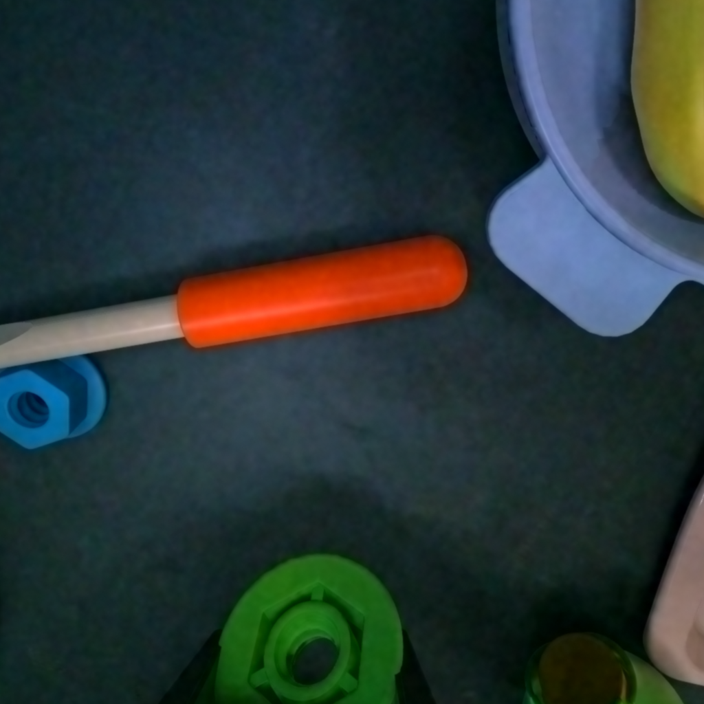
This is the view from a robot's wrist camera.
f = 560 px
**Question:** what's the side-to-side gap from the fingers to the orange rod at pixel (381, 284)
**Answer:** right 1.4 cm

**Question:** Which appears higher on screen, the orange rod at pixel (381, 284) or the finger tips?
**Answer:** the orange rod at pixel (381, 284)

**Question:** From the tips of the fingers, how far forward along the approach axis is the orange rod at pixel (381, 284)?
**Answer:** 3.1 cm

